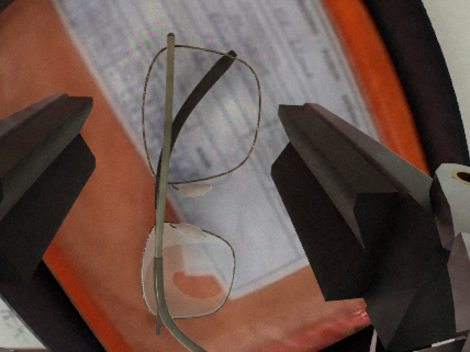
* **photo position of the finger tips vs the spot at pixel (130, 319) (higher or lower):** higher
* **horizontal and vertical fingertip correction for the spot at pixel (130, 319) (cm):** left: 3, then down: 10
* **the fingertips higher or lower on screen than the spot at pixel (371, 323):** higher
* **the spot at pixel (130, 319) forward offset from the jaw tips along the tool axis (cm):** 2
